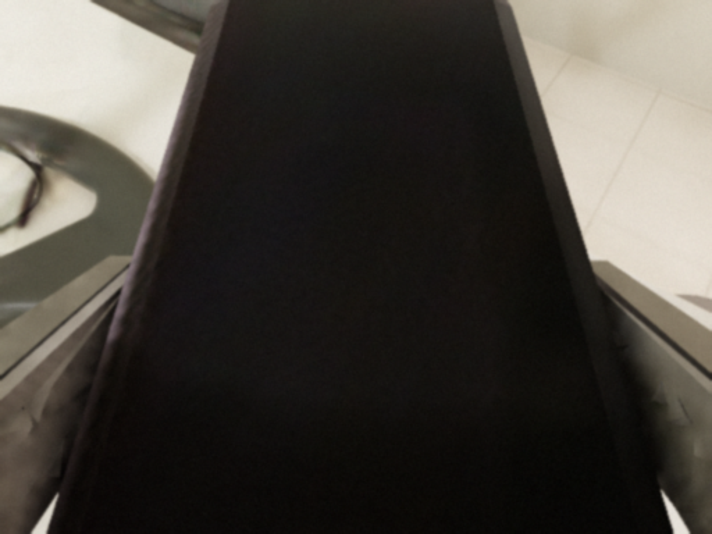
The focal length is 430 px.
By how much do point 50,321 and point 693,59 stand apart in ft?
6.633

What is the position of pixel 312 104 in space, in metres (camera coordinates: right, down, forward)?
(-0.007, -0.026, 0.070)

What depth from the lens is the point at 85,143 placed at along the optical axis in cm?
36.6

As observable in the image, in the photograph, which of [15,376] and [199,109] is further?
[199,109]

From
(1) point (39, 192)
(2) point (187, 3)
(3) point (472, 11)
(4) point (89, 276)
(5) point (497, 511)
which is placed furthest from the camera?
(2) point (187, 3)

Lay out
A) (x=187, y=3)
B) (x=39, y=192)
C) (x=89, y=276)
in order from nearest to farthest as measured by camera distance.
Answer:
(x=89, y=276)
(x=39, y=192)
(x=187, y=3)

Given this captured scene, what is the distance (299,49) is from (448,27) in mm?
28

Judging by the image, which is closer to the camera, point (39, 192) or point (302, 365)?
point (302, 365)

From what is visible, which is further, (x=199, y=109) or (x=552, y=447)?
(x=199, y=109)

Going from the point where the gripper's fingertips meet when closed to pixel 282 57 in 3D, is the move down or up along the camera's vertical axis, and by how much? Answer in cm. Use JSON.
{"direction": "up", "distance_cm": 4.3}

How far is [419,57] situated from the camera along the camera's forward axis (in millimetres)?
76

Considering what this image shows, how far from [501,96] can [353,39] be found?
2.9cm

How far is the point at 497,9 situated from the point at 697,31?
1.901 metres

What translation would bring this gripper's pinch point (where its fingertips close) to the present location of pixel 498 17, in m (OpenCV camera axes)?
(0.026, -0.053, 0.011)

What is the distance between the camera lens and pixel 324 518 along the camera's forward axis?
0.135 feet

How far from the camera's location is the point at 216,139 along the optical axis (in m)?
0.066

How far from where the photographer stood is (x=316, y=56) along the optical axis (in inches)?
2.98

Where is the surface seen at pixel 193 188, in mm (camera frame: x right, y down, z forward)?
(-23, -11, 61)

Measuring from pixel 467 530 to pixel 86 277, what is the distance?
2.27 inches

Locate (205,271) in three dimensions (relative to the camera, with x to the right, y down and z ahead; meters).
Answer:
(-0.019, 0.001, 0.054)

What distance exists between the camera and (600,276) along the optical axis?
0.209ft

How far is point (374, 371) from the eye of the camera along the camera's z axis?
48 mm

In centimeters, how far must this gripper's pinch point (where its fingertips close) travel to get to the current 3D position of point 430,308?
2.1

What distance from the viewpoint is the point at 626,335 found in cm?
5.4

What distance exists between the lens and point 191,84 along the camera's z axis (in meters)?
0.074

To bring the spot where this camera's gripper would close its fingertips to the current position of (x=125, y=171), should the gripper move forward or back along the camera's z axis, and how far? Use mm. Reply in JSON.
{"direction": "forward", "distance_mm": 281}
